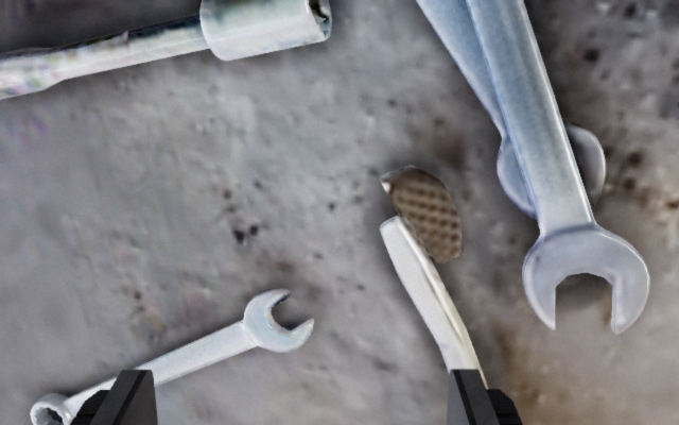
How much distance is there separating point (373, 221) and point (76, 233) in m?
0.13

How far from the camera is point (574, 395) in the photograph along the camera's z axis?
0.813 feet

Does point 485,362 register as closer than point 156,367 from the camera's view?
Yes

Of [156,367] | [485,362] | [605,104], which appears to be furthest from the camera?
[156,367]

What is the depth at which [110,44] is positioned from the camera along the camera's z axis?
8.79 inches

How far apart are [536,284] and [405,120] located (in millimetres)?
69

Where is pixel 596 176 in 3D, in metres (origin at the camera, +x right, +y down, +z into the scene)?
(0.081, -0.011, 0.210)

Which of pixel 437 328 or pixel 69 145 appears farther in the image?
pixel 69 145

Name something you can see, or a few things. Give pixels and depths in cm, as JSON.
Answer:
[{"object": "pedal", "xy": [429, 215], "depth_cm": 23.0}, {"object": "large silver combination wrench", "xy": [537, 112], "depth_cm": 20.2}]

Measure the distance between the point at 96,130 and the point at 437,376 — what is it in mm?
163

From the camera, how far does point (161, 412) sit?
0.30m

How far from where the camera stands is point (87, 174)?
0.26 meters

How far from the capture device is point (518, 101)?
20.2cm

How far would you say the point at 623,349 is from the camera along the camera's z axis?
0.24 metres

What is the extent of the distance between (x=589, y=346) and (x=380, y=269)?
8.0 cm

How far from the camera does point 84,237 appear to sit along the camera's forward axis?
274mm

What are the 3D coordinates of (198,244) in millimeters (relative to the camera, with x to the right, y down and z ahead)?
(-56, 13, 263)

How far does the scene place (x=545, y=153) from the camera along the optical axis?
20.5 centimetres
